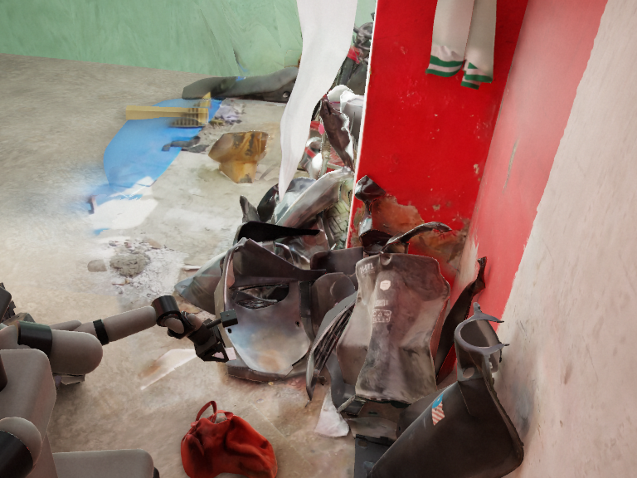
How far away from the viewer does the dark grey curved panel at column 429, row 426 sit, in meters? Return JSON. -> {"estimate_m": 1.46}
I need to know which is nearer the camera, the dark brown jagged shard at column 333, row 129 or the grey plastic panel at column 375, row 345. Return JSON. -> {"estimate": "grey plastic panel"}
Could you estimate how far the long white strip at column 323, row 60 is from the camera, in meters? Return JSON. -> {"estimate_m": 1.88}
